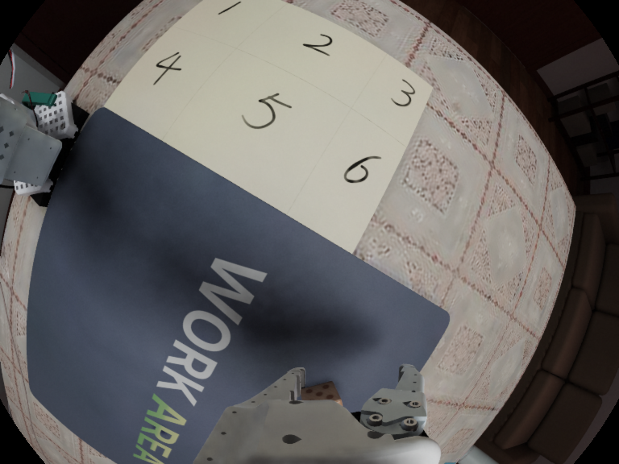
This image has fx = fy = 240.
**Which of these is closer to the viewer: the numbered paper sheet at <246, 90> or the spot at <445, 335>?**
the numbered paper sheet at <246, 90>

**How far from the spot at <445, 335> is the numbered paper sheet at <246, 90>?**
289 millimeters

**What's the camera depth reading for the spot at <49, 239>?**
134 millimeters

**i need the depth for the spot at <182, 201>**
159 millimeters

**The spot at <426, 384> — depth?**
201 millimeters

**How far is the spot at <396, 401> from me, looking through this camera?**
59 millimeters

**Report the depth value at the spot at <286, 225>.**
172 millimeters

